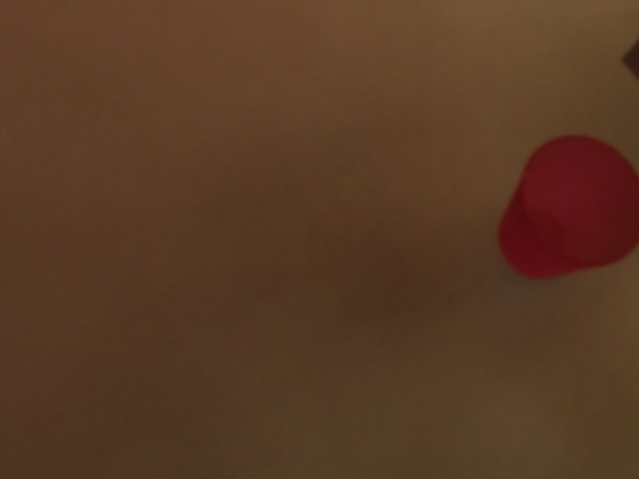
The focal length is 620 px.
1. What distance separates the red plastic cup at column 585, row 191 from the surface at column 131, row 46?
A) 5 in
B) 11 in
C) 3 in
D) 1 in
B) 11 in
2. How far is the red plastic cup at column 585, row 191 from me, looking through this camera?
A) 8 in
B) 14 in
B) 14 in
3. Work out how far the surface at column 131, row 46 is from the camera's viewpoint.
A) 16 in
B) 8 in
A) 16 in
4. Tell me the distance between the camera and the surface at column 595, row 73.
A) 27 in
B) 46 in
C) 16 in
C) 16 in
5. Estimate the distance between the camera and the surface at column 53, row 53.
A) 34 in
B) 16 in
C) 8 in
B) 16 in
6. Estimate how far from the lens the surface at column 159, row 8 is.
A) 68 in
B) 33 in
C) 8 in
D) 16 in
D) 16 in
